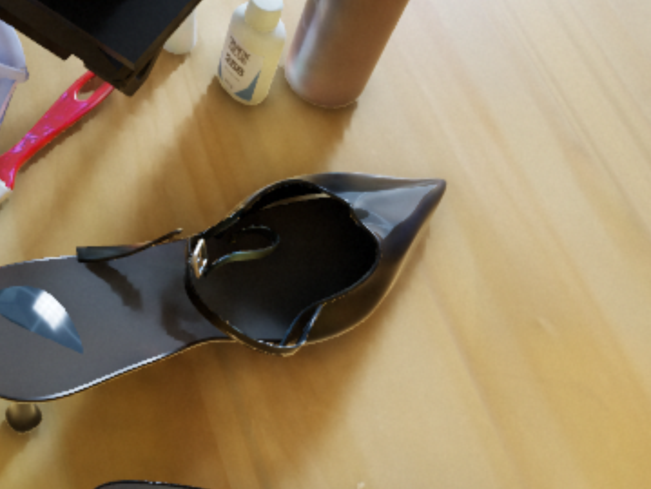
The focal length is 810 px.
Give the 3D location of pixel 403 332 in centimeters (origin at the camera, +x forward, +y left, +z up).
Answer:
(41.3, -3.8, -4.3)

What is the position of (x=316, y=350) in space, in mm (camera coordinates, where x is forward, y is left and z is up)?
(395, 5, -50)

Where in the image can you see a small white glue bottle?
[245,58]

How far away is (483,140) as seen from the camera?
1.595 feet

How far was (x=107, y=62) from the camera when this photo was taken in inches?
12.84

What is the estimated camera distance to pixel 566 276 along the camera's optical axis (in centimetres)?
45.7

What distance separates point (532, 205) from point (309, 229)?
0.452 feet

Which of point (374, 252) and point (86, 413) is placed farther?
point (374, 252)

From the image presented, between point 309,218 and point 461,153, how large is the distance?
111 millimetres

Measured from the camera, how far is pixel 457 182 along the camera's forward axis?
466 mm

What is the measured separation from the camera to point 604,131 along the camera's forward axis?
1.696 ft

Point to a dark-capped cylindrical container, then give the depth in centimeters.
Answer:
[354, 37], 41.2 centimeters

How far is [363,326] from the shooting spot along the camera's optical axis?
40.8cm

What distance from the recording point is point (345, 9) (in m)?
0.398

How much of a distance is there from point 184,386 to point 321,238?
0.344 ft

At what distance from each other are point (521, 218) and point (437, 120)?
75 mm

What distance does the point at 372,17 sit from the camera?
400 mm
